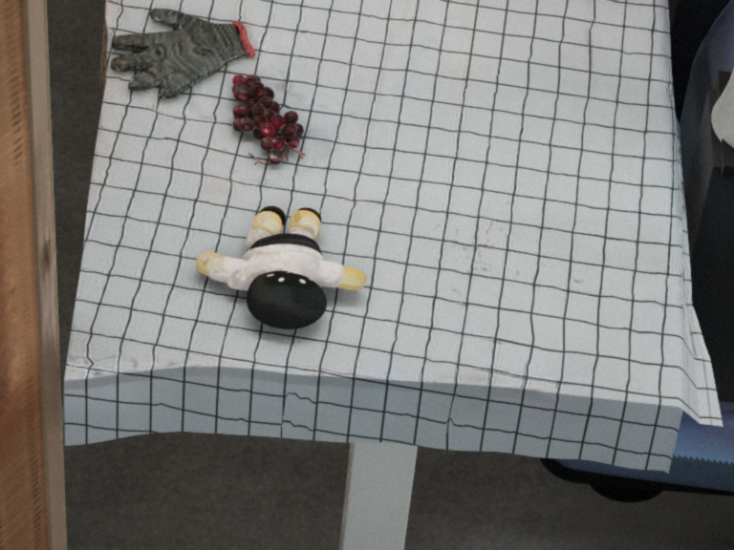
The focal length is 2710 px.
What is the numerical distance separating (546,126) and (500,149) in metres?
0.07

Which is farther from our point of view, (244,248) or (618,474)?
(618,474)

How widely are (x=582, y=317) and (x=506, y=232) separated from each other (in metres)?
0.15

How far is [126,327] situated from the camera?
10.077 feet

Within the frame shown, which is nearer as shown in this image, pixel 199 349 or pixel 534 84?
pixel 199 349

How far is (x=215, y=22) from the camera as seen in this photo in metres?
3.43

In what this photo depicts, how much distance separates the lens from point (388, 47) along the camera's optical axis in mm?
3423

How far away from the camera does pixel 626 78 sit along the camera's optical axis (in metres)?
3.41

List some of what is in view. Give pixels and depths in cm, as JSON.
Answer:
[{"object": "grey knitted glove", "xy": [187, 52], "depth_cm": 337.1}]

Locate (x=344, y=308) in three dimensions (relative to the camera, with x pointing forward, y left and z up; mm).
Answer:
(3116, 26, -39)

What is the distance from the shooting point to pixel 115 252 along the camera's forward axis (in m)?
3.15

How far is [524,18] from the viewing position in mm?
3477

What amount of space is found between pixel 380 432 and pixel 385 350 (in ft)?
0.33

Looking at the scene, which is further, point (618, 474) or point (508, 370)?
point (618, 474)

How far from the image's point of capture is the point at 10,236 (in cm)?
290.4

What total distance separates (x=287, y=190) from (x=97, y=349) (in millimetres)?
336

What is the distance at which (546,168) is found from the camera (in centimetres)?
329.4

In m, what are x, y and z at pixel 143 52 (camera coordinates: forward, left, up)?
(3.368, 0.277, 0.277)
